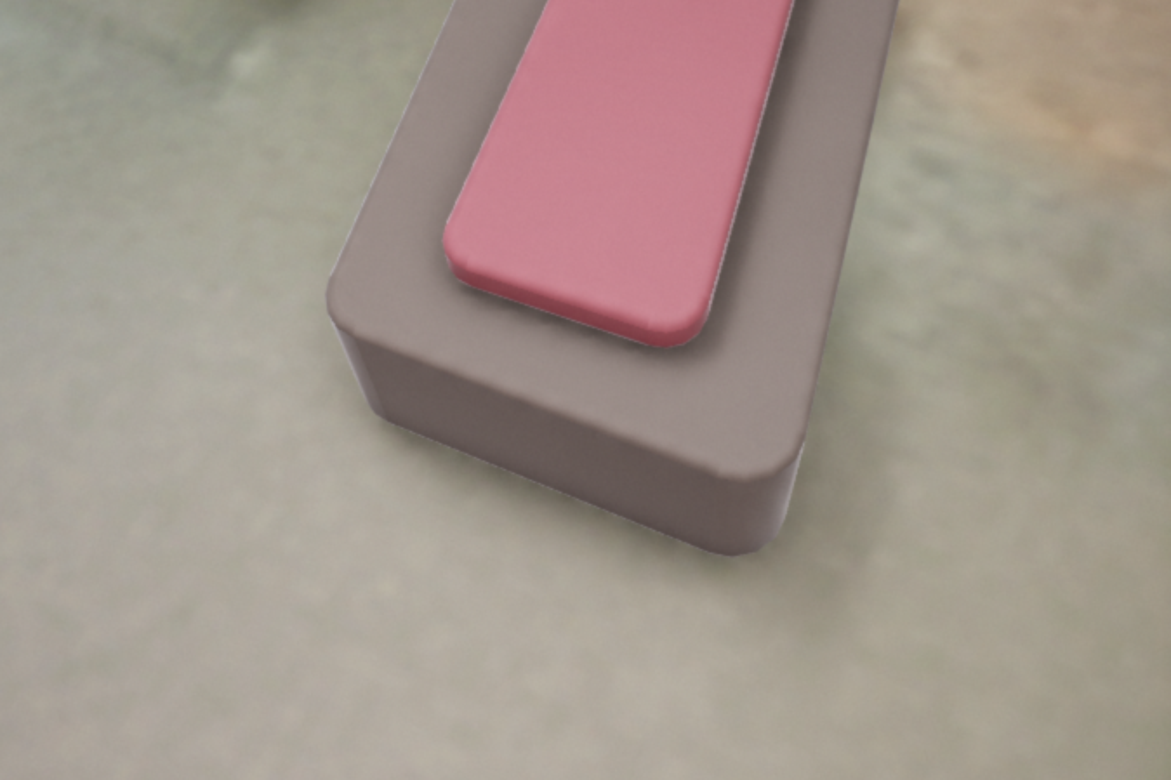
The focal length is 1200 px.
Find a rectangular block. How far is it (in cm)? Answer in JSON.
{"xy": [595, 181], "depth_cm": 28.4}
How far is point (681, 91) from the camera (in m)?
0.293
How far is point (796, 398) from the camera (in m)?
0.266
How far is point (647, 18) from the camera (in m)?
0.306
